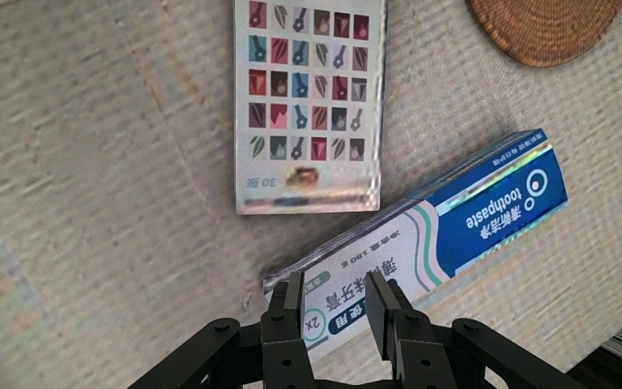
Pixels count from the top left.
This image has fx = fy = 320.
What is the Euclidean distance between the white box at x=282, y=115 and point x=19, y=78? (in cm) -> About 15.2 cm.
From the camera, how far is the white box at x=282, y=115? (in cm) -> About 20.3 cm.
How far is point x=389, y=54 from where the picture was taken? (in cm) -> About 23.2 cm.
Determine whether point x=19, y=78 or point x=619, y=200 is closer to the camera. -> Point x=19, y=78.
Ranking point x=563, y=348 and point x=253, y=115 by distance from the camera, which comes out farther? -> Point x=563, y=348.
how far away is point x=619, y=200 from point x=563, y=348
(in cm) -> About 14.7 cm.
